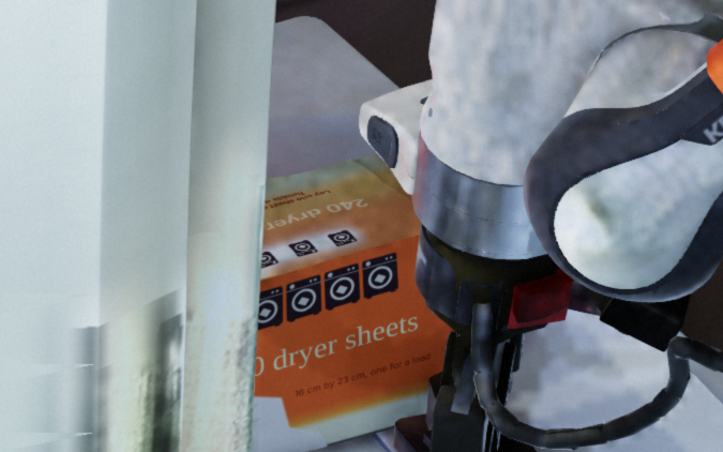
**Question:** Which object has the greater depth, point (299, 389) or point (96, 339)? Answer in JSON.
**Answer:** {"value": "point (299, 389)"}

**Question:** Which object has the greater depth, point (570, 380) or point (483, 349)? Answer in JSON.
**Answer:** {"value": "point (570, 380)"}

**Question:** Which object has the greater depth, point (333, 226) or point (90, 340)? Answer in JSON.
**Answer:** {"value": "point (333, 226)"}

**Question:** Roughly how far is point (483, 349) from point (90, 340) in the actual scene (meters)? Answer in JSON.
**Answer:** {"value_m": 0.97}

